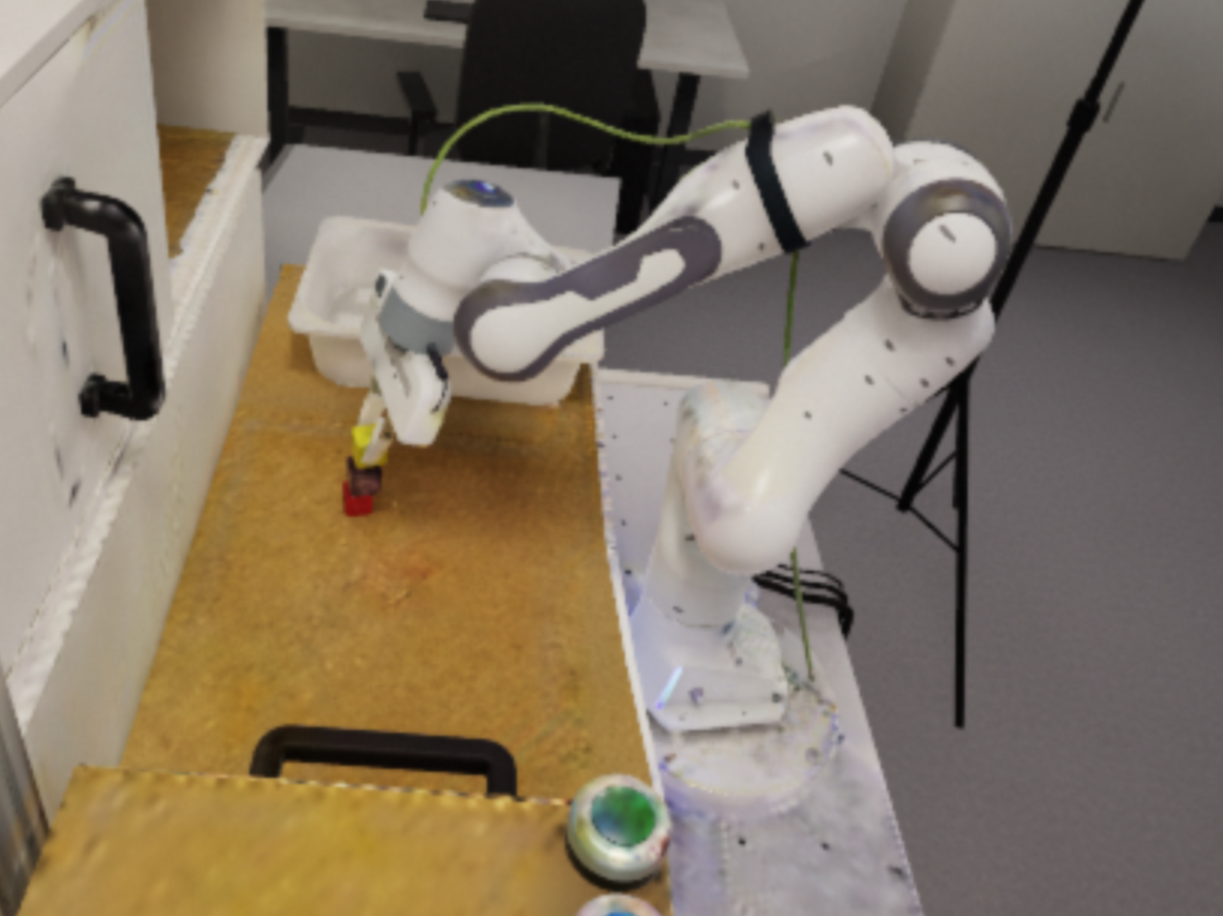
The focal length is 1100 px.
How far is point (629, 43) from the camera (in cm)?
277.4
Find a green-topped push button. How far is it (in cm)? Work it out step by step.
Pixel: (608, 863)
Endpoints: (564, 833), (672, 833)
Span in pixels = 672 − 564 = 108 px
Physical span ≈ 7.3 cm
Depth = focal length × physical span ÷ span in pixels = 1100 × 7.3 ÷ 108 = 74.4 cm
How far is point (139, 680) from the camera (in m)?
1.052
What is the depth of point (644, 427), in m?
1.793
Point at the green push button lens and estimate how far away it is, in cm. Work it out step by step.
Pixel: (626, 809)
Endpoints: (592, 816), (654, 816)
Span in pixels = 654 − 592 = 62 px
Physical span ≈ 4.2 cm
Depth = focal length × physical span ÷ span in pixels = 1100 × 4.2 ÷ 62 = 74.5 cm
